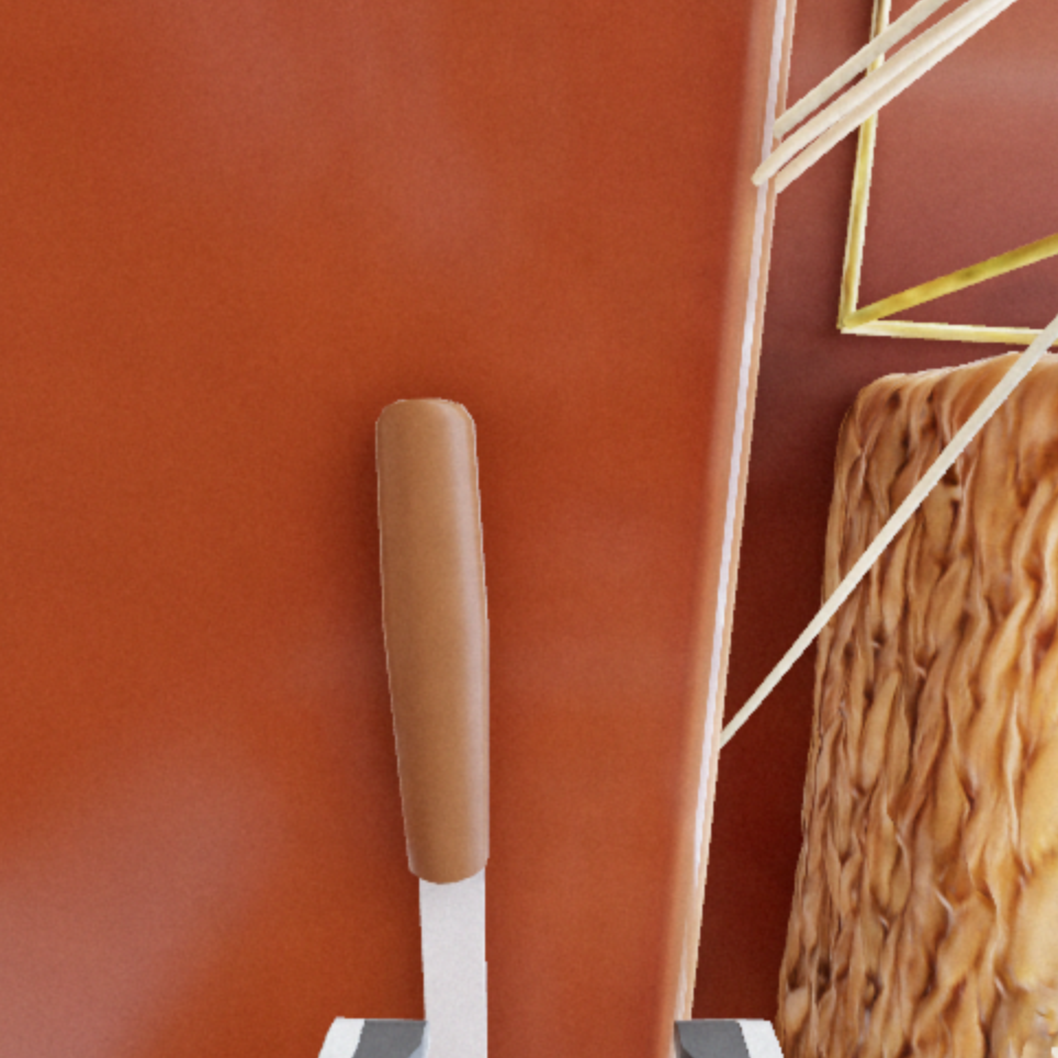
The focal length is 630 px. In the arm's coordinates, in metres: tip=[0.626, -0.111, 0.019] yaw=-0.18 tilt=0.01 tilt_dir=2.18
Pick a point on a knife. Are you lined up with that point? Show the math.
Knife: at (437, 826)
Spot straight below the gripper: (554, 928)
Offset right in the picture: about -0.020 m
Offset up in the picture: about 0.029 m
Picture right, in the arm's axes = (cos(yaw), sin(yaw)) = (cos(-0.18), sin(-0.18)) = (0.984, -0.179)
Picture up, in the arm's axes = (-sin(yaw), cos(yaw)) = (0.179, 0.984)
Move = offset right * picture right + offset up * picture up = -0.020 * (0.984, -0.179) + 0.029 * (0.179, 0.984) = (-0.014, 0.032) m
Goal = tip + move = (0.626, -0.111) + (-0.014, 0.032) = (0.612, -0.079) m
Distance to move = sqrt((-0.014)^2 + 0.032^2) = 0.035 m
Lined up (within 0.02 m)? 0.035 >= 0.02, so no
